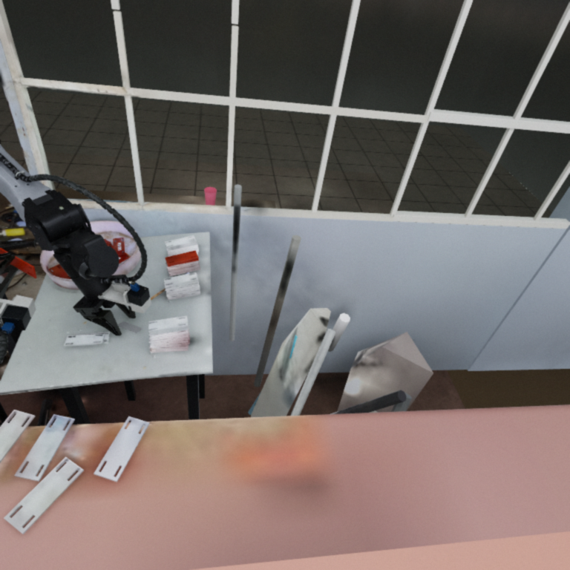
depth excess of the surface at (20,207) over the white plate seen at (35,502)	27.8 centimetres
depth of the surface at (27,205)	69.5 centimetres
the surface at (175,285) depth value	91.6 centimetres
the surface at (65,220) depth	71.8 centimetres
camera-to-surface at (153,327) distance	79.0 centimetres
